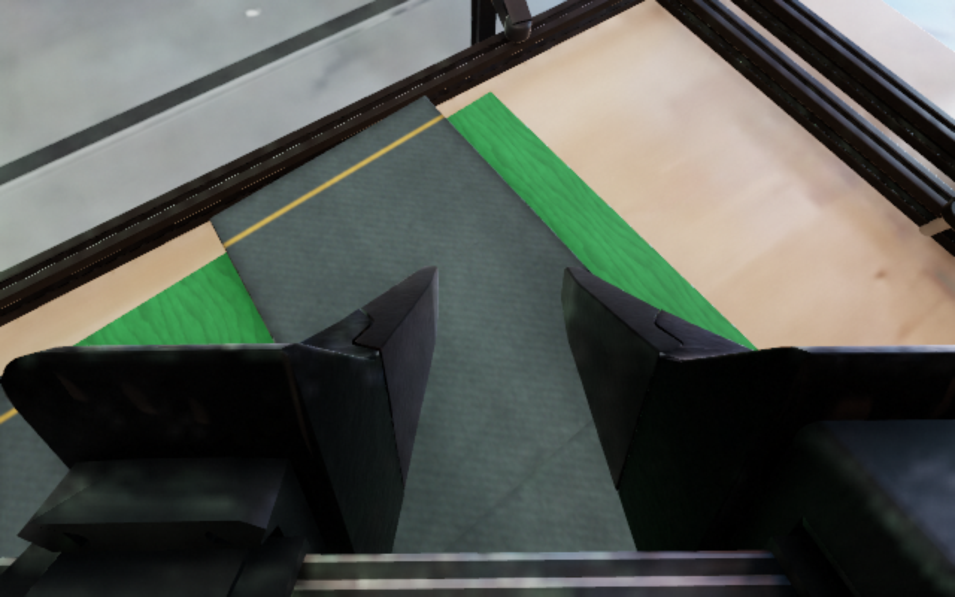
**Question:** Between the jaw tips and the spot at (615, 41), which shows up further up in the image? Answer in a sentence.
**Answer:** The spot at (615, 41) is further up in the image.

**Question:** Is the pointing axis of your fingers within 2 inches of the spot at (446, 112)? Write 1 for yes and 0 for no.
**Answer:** 1

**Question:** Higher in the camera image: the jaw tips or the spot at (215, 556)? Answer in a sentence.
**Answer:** The jaw tips are higher in the camera image.

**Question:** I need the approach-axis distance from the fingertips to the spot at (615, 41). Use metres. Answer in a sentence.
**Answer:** Counting only the direction the gripper points, the spot at (615, 41) is ahead of the jaw tips by 0.303 metres.

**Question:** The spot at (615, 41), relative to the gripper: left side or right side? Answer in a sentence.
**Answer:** To reach the spot at (615, 41), the hand has to go right.

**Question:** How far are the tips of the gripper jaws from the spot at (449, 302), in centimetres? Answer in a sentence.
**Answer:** The gap between the jaw tips and the spot at (449, 302) is about 4.2 centimetres.

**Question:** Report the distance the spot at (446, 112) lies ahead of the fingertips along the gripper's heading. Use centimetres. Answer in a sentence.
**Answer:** Ignoring sideways offset, the spot at (446, 112) is ahead of the fingertips along the tool axis by 24.0 centimetres.

